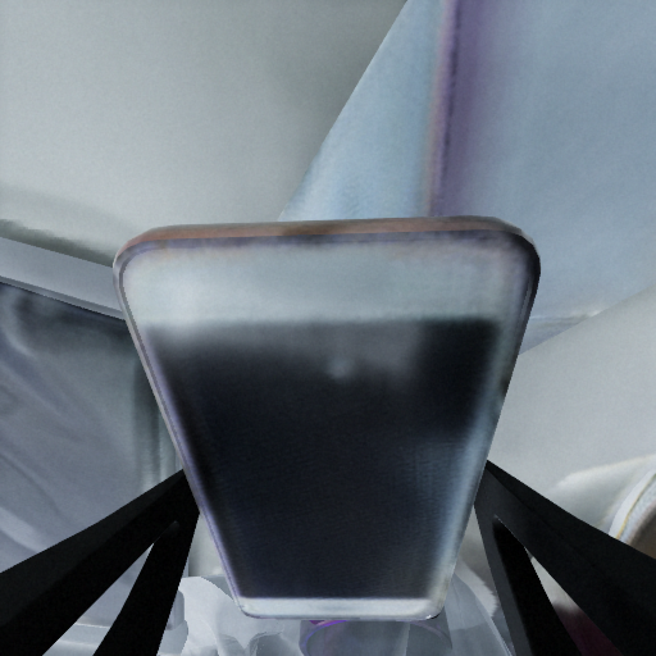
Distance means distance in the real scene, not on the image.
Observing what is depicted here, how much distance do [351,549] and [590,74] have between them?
16.0cm

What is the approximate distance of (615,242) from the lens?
5.12 inches

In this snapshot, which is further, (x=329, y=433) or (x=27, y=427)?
(x=27, y=427)

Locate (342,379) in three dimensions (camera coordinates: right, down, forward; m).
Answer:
(0.003, 0.011, 0.081)

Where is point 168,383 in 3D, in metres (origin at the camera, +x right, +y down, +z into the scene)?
(-0.036, 0.013, 0.083)

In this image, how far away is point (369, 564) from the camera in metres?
0.12

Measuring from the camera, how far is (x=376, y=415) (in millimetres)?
87

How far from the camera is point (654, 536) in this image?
18.7 centimetres

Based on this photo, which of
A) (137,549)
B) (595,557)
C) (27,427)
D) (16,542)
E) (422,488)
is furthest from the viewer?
(16,542)

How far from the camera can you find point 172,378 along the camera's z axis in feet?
0.27

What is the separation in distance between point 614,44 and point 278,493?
0.514 ft

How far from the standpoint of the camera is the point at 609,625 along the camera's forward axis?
0.05 m

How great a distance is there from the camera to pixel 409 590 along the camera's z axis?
134 millimetres

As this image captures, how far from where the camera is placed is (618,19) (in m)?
0.10

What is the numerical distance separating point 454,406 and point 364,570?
0.08m

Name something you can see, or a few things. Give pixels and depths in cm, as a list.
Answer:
- mobile phone (262, 373): 8.1 cm

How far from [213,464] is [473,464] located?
0.225 ft

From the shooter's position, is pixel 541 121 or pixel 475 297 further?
pixel 541 121
